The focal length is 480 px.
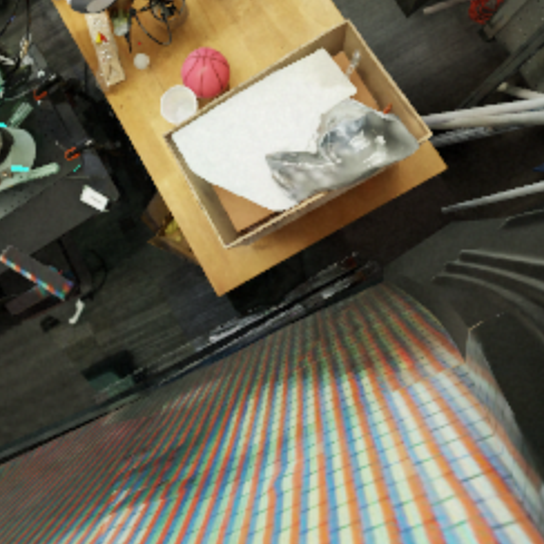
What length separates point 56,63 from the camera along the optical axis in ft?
6.59

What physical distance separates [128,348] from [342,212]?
131.0 centimetres

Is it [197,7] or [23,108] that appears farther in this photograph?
[23,108]

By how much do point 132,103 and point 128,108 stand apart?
0.02 m

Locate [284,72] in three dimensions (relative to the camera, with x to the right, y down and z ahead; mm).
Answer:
(24, -370, 879)

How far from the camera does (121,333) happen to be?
6.886ft

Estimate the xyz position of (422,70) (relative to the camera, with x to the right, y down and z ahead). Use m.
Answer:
(0.569, -0.781, 1.925)

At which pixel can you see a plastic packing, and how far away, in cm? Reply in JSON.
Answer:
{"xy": [311, 154], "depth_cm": 83.3}

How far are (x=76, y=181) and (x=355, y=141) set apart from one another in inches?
34.13

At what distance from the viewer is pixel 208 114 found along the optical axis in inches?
34.77

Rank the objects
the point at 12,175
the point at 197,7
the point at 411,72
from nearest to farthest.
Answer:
the point at 197,7 < the point at 12,175 < the point at 411,72

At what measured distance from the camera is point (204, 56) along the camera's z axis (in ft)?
3.44

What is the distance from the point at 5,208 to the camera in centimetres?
133.2

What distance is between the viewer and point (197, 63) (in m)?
1.05

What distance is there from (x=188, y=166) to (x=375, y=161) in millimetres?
349

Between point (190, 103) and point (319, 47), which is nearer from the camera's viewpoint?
point (319, 47)

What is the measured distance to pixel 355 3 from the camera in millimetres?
1914

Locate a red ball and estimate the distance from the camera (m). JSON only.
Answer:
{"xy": [208, 72], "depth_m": 1.050}

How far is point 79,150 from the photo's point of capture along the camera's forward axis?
127.9cm
